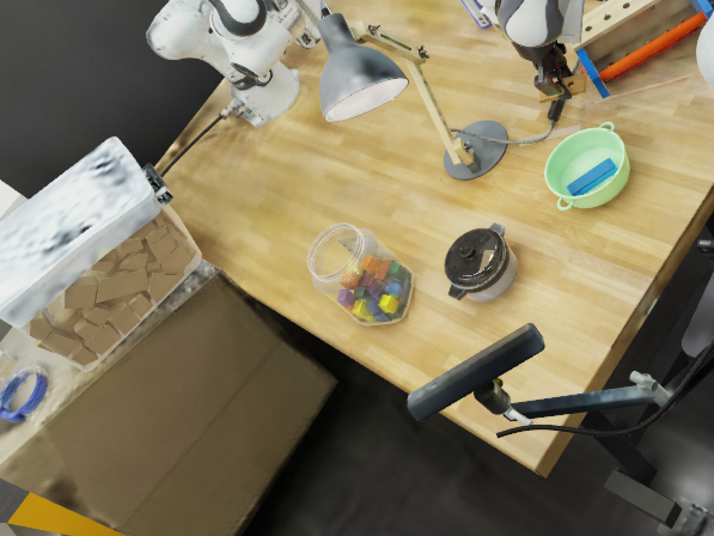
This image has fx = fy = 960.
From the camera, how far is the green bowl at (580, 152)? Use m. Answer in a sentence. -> The range from the camera to the green bowl at (580, 152) is 1.77 meters.
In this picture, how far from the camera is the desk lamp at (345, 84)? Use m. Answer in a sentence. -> The desk lamp at (345, 84) appears at a camera distance of 1.52 meters.
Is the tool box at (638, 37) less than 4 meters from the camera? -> Yep
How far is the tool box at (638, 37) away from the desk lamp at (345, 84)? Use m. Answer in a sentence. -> A straight line from the tool box at (638, 37) to the desk lamp at (345, 84) would be 0.67 meters long.
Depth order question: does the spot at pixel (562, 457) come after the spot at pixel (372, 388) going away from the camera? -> Nope
